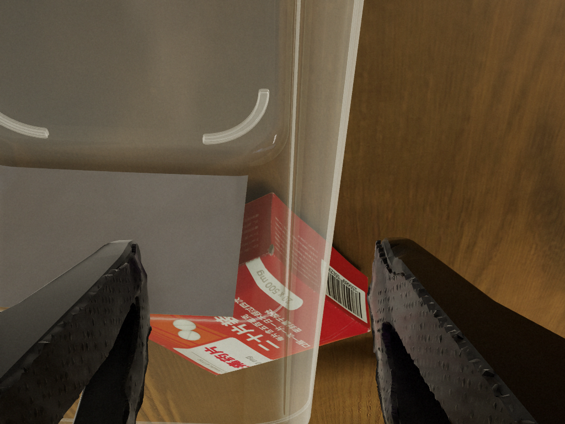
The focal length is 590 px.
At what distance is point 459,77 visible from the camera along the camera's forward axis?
0.186 meters

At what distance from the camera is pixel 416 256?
9.2 centimetres

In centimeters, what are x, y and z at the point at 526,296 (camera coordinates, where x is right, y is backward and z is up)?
(11.3, -27.5, -3.9)

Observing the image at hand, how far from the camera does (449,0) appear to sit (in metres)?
0.167

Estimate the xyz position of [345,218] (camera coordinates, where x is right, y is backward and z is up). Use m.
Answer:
(0.025, -0.239, -0.003)

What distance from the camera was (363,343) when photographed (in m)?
0.314

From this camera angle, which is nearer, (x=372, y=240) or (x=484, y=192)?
(x=484, y=192)

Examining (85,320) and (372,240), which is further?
(372,240)

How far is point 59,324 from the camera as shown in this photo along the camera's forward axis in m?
0.069

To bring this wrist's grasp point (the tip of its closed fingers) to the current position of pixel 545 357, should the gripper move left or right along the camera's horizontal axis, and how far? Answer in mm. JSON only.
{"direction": "right", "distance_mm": 31}

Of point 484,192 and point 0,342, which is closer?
point 0,342

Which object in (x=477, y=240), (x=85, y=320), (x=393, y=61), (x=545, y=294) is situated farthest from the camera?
(x=545, y=294)

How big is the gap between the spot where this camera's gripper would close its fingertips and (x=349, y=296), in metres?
0.138

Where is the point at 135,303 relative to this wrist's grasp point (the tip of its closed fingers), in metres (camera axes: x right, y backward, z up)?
(-0.021, 0.011, -0.007)

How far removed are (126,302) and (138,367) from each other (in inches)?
0.57

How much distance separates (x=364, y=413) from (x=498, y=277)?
0.161 meters

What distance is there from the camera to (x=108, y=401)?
9.5 centimetres

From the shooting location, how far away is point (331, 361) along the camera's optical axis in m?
0.331

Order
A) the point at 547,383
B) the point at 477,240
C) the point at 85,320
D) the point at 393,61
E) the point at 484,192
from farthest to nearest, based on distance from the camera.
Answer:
the point at 477,240 > the point at 484,192 > the point at 393,61 > the point at 85,320 > the point at 547,383

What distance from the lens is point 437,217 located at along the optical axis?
236 millimetres

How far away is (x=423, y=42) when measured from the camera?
177mm

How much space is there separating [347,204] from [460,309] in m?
0.161

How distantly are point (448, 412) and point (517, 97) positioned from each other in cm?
14.7

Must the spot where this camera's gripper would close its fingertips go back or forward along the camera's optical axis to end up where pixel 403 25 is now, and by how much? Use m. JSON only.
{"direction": "forward", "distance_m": 0.062}

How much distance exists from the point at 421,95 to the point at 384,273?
0.109 metres

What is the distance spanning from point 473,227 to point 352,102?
82 mm

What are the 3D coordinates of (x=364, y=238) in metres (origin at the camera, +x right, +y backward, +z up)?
(0.034, -0.248, -0.011)
